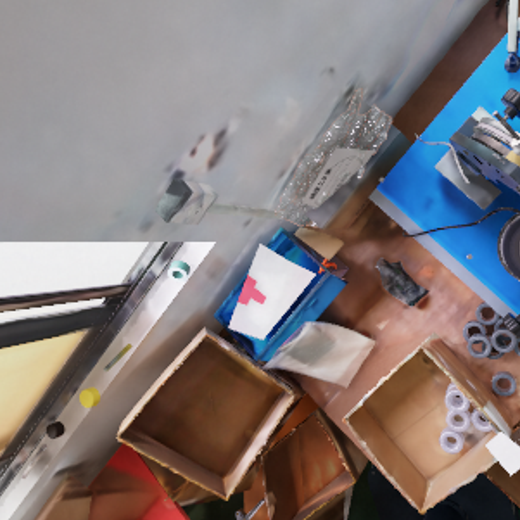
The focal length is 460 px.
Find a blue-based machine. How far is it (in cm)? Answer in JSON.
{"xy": [450, 161], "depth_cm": 98.2}
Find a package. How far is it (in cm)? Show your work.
Pixel: (348, 147)
Opposite edges: (298, 236), (384, 112)
Apparent span = sqrt((384 - 298)^2 + (236 - 112)^2) = 151 px
Physical span: about 38.1 cm
Distance from the camera = focal length * physical span / apparent span = 460 * 38.1 / 151 = 116.1 cm
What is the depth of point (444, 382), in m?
1.321
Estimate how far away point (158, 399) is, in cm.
129.5
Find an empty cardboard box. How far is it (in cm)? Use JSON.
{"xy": [194, 425], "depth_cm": 131.5}
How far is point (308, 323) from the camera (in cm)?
122.8
